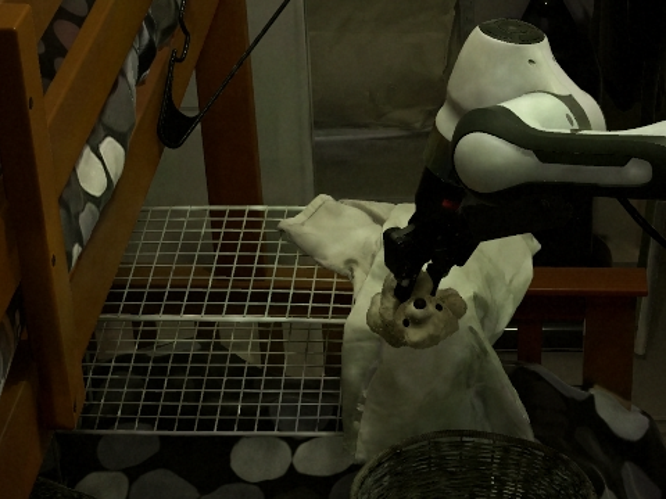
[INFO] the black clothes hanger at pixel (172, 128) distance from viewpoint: 6.5 ft.
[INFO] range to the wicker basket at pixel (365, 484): 6.7 ft.
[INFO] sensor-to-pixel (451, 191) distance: 6.2 ft.
